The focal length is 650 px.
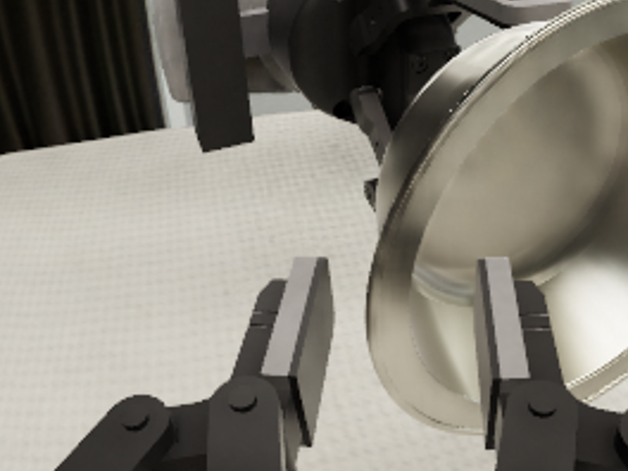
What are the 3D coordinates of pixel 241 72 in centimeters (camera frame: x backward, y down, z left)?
(-27.7, -7.0, 3.3)

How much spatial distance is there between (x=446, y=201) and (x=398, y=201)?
66 mm

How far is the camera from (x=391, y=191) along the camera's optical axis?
145 millimetres

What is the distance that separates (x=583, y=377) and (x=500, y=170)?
0.068 metres

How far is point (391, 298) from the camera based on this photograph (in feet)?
0.425

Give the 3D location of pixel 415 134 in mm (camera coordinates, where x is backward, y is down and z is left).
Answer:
(-139, -22, -22)

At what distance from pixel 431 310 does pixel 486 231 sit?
31 mm

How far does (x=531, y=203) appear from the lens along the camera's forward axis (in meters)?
0.189

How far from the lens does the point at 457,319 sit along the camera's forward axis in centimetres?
18.4

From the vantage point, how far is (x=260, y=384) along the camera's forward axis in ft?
0.367

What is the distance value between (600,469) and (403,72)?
157 millimetres

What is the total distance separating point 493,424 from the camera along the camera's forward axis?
0.115 metres

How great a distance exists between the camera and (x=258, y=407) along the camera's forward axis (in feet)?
0.353

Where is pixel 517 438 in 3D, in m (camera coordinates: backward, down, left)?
(-0.095, 0.033, -0.031)

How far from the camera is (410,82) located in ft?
0.712

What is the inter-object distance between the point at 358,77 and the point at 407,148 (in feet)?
0.431

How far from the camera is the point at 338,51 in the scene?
0.851 feet

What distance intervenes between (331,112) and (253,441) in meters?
0.195
